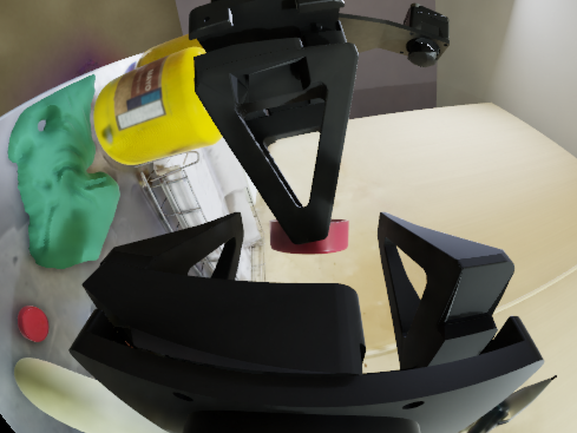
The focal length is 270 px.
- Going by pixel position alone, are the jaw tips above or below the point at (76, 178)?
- In the image, the jaw tips are below the point at (76, 178).
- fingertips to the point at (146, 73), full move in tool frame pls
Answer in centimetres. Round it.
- Go 23 centimetres to the left, 8 centimetres up and 22 centimetres forward.
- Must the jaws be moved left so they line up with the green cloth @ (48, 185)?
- Yes.
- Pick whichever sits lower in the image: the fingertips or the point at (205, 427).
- In the image, the point at (205, 427) appears lower than the fingertips.
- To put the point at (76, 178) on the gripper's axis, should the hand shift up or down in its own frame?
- It's down in the gripper's frame.
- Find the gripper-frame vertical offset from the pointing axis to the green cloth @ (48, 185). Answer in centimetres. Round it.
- Go 1 centimetre down.
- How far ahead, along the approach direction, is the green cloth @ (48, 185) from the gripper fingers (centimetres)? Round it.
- About 6 centimetres.
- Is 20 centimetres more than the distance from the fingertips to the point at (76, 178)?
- No.
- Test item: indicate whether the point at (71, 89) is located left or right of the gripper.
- For the point at (71, 89), it's left.
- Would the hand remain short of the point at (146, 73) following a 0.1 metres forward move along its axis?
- Yes.
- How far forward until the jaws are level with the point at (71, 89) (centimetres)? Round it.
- 16 centimetres in the pointing direction.
